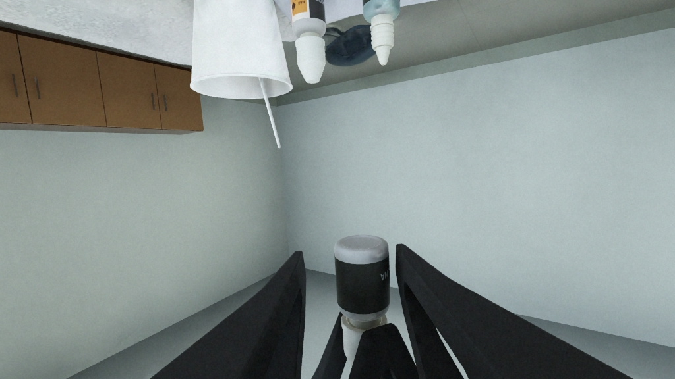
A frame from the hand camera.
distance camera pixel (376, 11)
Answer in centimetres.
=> 16.4 centimetres
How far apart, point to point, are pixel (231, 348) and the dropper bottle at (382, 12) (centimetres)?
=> 17.7 centimetres
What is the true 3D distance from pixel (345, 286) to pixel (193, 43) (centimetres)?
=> 18.0 centimetres
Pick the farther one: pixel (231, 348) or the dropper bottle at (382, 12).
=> The dropper bottle at (382, 12)
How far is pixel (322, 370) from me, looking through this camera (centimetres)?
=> 13.0 centimetres
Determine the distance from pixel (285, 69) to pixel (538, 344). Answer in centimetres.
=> 19.8 centimetres
